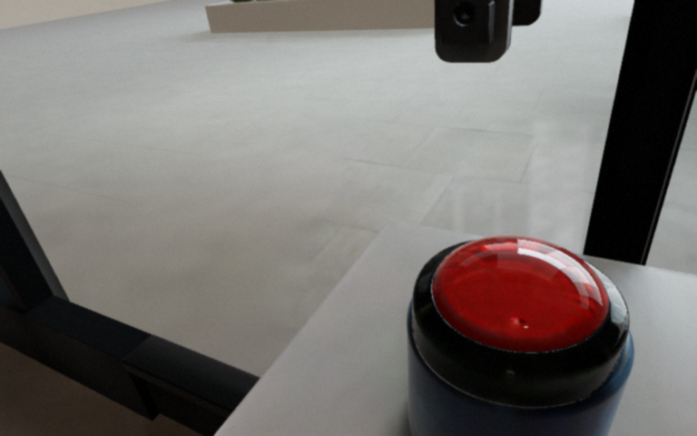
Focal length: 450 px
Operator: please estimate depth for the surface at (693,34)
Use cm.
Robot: 30.8cm
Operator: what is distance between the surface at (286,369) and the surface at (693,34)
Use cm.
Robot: 36.6cm
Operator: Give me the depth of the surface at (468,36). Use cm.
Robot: 13.2cm
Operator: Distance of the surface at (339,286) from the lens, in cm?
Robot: 39.9cm
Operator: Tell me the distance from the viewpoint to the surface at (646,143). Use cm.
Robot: 35.2cm
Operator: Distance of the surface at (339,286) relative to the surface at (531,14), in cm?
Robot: 27.1cm
